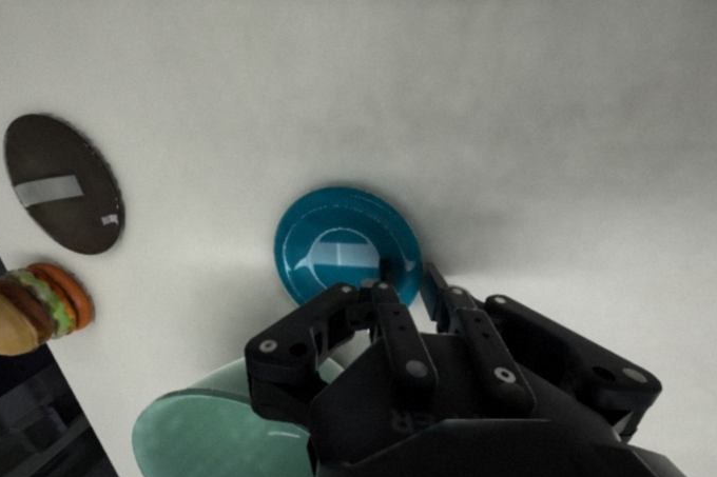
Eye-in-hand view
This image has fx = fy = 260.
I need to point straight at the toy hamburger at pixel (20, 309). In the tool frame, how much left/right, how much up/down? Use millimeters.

left: 320 millimeters, down: 49 millimeters

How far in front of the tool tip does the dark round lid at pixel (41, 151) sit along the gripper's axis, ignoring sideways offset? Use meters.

approx. 0.046 meters

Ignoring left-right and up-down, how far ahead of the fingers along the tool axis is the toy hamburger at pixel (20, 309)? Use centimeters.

approx. 2.1 centimeters

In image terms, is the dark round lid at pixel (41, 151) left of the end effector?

yes

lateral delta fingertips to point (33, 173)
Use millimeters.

left: 292 millimeters

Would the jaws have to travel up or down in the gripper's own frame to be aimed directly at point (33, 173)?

up

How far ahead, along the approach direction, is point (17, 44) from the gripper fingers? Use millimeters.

approx. 57 millimeters

